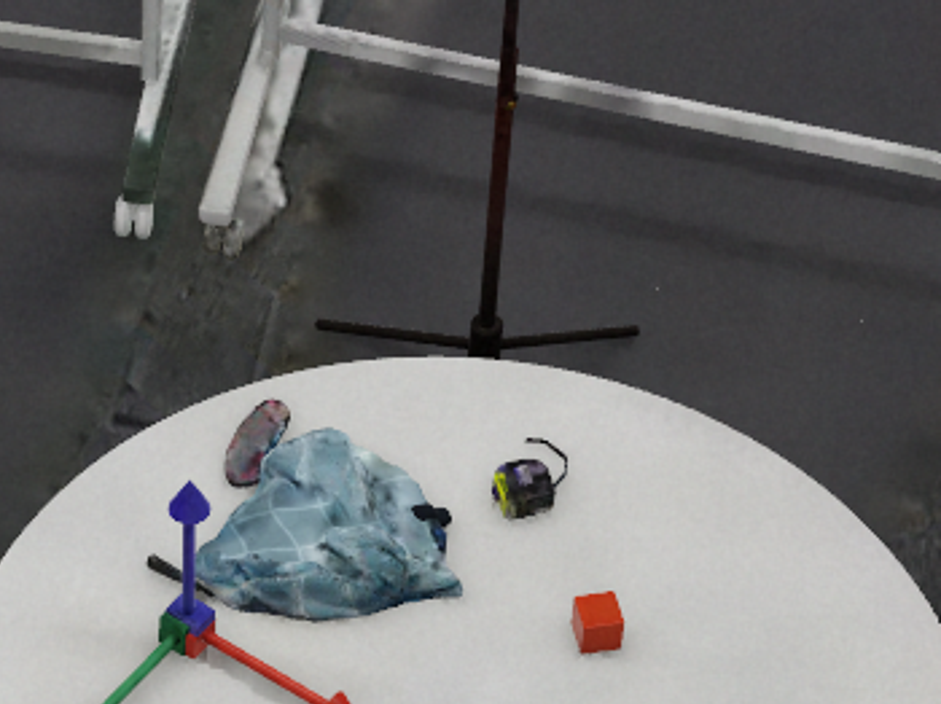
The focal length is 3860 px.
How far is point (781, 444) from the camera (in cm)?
573.5
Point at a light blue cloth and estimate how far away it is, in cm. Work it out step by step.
Location: (334, 549)
Endpoints: (204, 543), (438, 507)
Size in pixels = √((438 − 204)² + (543 − 507)²) = 237 px
Physical size ≈ 28.6 cm
Depth = focal length × physical size / size in pixels = 3860 × 28.6 / 237 = 465.8 cm
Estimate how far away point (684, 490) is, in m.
4.713
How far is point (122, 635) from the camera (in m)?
4.572
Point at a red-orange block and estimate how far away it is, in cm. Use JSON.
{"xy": [603, 632], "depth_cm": 452.0}
